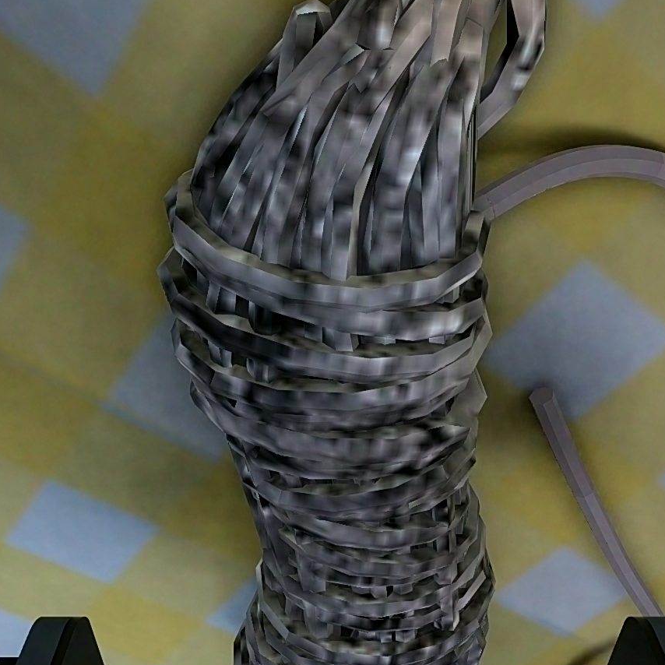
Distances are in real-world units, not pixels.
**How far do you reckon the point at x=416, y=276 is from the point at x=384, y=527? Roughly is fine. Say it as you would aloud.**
Four centimetres

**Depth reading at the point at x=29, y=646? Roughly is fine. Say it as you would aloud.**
Ten centimetres

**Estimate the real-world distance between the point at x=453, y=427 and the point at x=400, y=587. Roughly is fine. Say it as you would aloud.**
Four centimetres

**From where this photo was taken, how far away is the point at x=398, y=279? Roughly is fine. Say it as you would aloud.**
Nine centimetres

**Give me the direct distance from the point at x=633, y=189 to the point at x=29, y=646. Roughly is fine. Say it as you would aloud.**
Twelve centimetres

